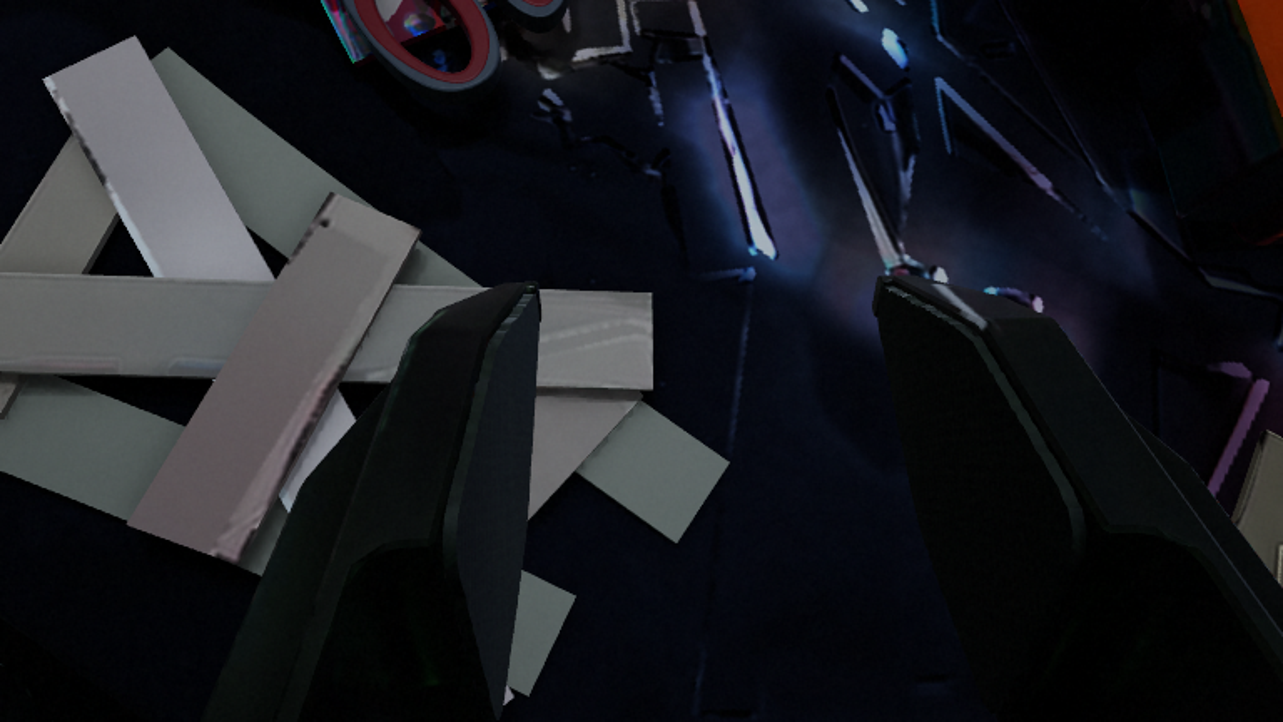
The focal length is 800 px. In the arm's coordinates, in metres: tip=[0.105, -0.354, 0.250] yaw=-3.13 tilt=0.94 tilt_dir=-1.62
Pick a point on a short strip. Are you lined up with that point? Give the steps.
Short strip: pixel (218, 513)
Going straight down, the gripper lands at: (631, 469)
Error right in the image ≈ -0.120 m
Error up in the image ≈ -0.017 m
Image right, in the arm's axes = (cos(yaw), sin(yaw)) = (cos(-3.13), sin(-3.13)) = (-1.000, -0.012)
Image up, in the arm's axes = (-sin(yaw), cos(yaw)) = (0.012, -1.000)
Move = error right × image right + error up × image up = -0.120 × (-1.000, -0.012) + (-0.017) × (0.012, -1.000) = (0.120, 0.018) m
New position = tip + move = (0.105, -0.354) + (0.120, 0.018) = (0.225, -0.336) m
Distance to move = √(0.120² + 0.018²) = 0.121 m
Lined up (within 0.02 m)? 0.121 ≥ 0.02, so no
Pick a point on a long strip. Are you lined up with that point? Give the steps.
Long strip: pixel (152, 328)
Going straight down, the gripper lands at: (631, 469)
Error right in the image ≈ -0.149 m
Error up in the image ≈ 0.040 m
Image right, in the arm's axes = (cos(yaw), sin(yaw)) = (cos(-3.13), sin(-3.13)) = (-1.000, -0.012)
Image up, in the arm's axes = (-sin(yaw), cos(yaw)) = (0.012, -1.000)
Move = error right × image right + error up × image up = -0.149 × (-1.000, -0.012) + 0.040 × (0.012, -1.000) = (0.149, -0.038) m
New position = tip + move = (0.105, -0.354) + (0.149, -0.038) = (0.254, -0.392) m
Distance to move = √(0.149² + (-0.038)²) = 0.154 m
Lined up (within 0.02 m)? 0.154 ≥ 0.02, so no
